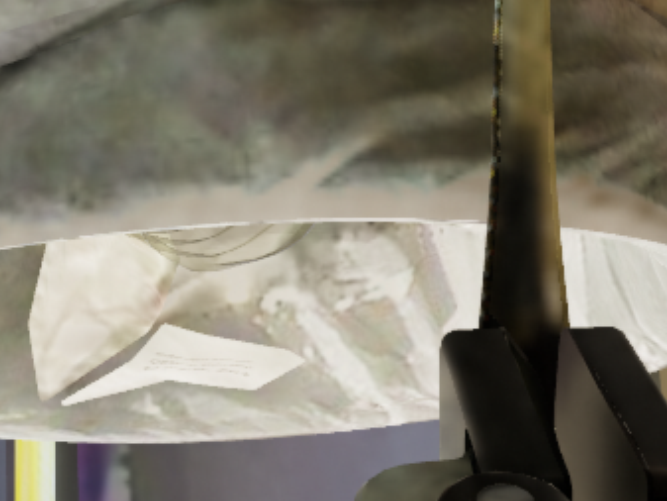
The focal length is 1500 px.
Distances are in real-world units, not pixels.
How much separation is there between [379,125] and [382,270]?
23.7cm

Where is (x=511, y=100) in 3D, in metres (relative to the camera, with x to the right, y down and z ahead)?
(0.020, -0.017, 0.171)

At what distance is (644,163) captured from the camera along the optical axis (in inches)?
12.84

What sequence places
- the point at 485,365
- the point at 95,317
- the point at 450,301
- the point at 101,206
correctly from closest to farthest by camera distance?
the point at 485,365, the point at 101,206, the point at 95,317, the point at 450,301

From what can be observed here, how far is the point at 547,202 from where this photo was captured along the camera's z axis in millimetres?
172

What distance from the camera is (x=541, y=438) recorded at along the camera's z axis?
0.461 feet

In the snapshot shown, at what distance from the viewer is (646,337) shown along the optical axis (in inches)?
17.90

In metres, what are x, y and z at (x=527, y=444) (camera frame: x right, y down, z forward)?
(0.018, 0.018, 0.140)

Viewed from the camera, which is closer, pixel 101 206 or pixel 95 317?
pixel 101 206

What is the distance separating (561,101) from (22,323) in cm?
24.5

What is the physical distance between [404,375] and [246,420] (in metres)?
0.060

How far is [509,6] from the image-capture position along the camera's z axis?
17.1cm

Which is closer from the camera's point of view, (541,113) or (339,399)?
(541,113)

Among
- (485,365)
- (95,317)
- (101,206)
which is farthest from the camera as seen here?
(95,317)

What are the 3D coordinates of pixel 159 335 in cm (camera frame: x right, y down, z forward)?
(-5.3, 2.6, 45.9)

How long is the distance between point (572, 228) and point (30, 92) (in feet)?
0.370

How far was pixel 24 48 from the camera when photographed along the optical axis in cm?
30.3

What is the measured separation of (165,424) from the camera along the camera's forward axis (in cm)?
53.1

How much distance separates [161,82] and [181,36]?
0.011 m

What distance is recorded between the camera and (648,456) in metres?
0.137

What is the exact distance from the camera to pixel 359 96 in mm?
296

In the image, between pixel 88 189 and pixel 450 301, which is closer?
pixel 88 189

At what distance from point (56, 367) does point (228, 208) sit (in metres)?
0.199
